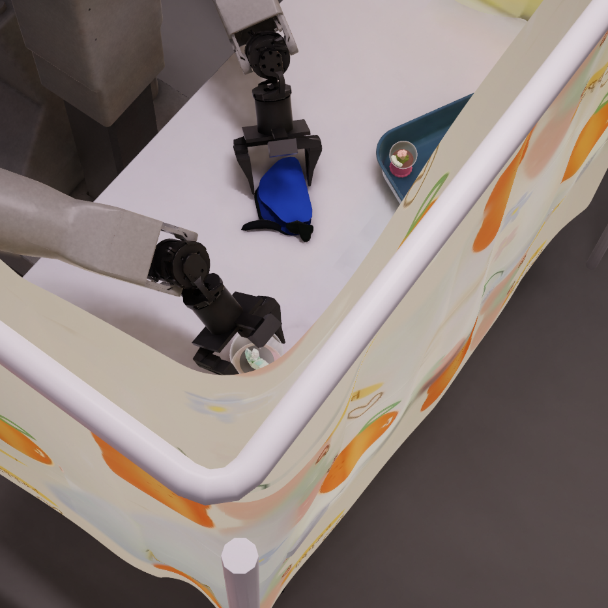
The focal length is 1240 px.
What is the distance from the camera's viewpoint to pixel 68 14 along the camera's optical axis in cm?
186.1

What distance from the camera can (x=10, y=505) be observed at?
2.557m

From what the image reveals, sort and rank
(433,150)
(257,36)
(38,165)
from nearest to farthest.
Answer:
(257,36) → (433,150) → (38,165)

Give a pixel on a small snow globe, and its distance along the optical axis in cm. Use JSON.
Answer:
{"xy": [397, 166], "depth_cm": 200.1}

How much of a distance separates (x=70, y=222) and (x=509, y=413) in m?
1.321

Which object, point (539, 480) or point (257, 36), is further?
point (539, 480)

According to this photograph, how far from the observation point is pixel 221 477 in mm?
828

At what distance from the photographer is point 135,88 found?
2.152 meters

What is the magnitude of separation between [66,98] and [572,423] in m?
1.266

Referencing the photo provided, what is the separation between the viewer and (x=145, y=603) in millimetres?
2487

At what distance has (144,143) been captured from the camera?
93.29 inches

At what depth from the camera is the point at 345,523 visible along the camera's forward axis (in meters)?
2.562

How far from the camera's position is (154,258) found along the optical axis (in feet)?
5.615

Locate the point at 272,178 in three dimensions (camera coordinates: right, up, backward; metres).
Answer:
(-0.051, 0.203, -2.008)

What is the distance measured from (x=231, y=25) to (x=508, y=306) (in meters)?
1.126

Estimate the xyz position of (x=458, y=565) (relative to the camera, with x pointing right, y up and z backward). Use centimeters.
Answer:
(31.4, -53.3, -253.5)

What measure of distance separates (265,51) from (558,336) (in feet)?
3.785

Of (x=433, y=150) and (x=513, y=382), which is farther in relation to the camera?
(x=513, y=382)
